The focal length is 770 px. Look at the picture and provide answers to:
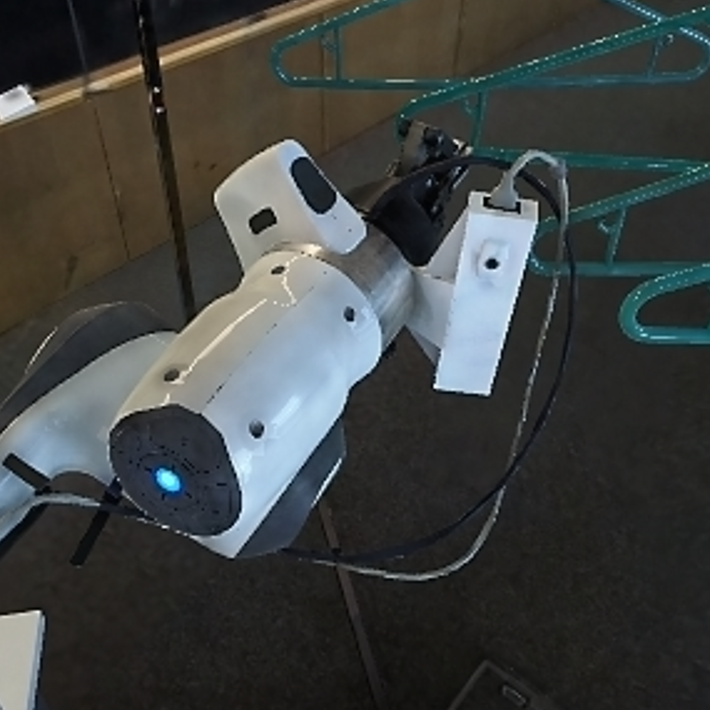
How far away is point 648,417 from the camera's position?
227.0 centimetres

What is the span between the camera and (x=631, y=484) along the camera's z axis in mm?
2084

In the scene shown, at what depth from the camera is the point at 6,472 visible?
0.40 m

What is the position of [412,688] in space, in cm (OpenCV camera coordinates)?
(13.7, 73.4, 167.9)

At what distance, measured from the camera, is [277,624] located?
70.62 inches

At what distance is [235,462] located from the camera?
0.33 metres

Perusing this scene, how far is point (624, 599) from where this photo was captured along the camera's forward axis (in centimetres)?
183.0

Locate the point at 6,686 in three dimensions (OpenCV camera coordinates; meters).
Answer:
(-0.403, 0.390, 0.946)

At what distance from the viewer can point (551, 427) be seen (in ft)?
7.34

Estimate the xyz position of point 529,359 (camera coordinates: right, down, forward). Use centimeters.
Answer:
(58.2, 1.5, 244.9)

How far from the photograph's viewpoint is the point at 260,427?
34.3 cm

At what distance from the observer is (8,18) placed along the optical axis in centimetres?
208.9
